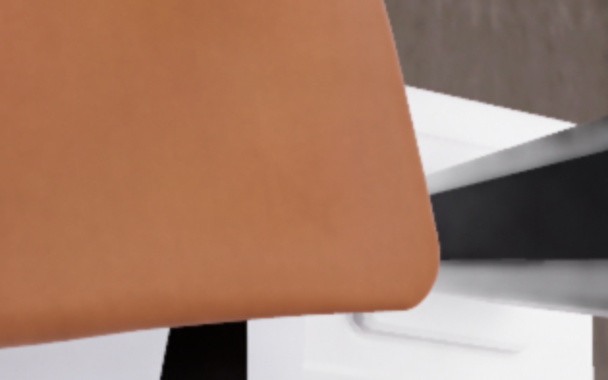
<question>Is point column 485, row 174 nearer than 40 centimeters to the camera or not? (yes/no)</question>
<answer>No.</answer>
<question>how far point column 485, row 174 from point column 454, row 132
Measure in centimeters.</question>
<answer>Roughly 23.1 centimeters.</answer>
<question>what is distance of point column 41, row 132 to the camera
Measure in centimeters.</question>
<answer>Roughly 6.1 centimeters.</answer>
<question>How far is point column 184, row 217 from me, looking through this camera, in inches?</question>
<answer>Roughly 2.6 inches.</answer>
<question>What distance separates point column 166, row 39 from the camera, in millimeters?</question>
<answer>Roughly 69 millimeters.</answer>
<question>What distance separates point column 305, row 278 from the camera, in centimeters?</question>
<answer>Roughly 7.2 centimeters.</answer>
